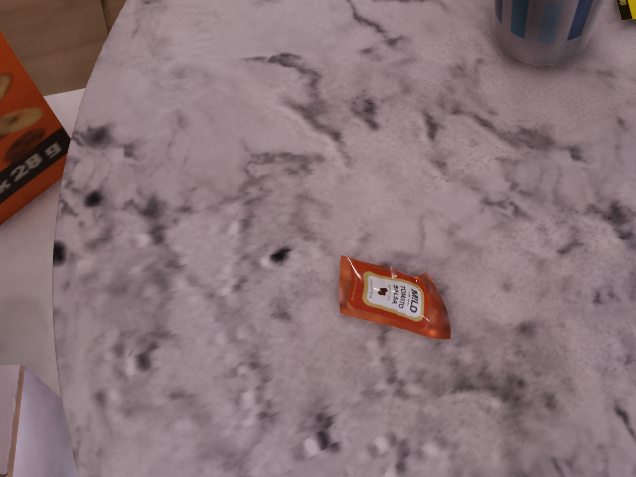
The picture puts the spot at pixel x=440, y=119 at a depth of 24.2 in.
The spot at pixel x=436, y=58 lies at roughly 25.2 in from the camera.
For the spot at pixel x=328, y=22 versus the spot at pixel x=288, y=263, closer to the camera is the spot at pixel x=288, y=263.
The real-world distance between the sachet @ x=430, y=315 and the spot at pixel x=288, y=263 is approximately 3.8 in.
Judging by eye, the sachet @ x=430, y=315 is 21.2 in from the camera.
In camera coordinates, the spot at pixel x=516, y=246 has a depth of 22.1 in.
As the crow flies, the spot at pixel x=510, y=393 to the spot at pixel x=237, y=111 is 10.7 in.
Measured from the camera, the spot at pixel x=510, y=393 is 20.3 in away.
